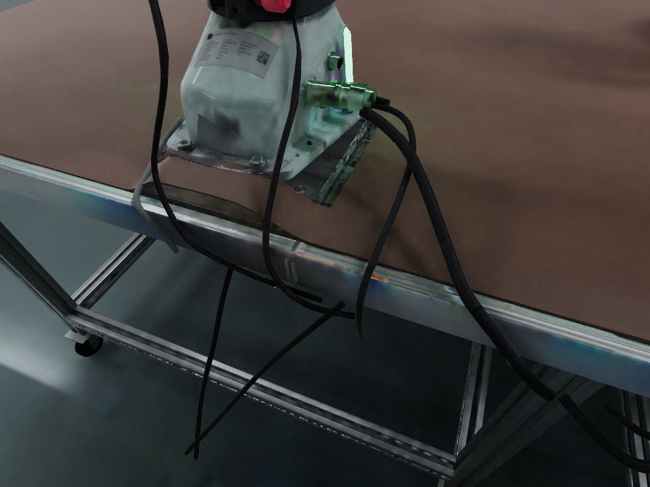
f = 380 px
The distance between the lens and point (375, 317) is 1.124 meters.
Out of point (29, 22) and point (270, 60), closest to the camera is point (270, 60).
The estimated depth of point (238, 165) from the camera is 0.353 meters.
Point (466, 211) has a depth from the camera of 0.341 meters.
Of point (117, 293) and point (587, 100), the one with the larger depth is point (117, 293).
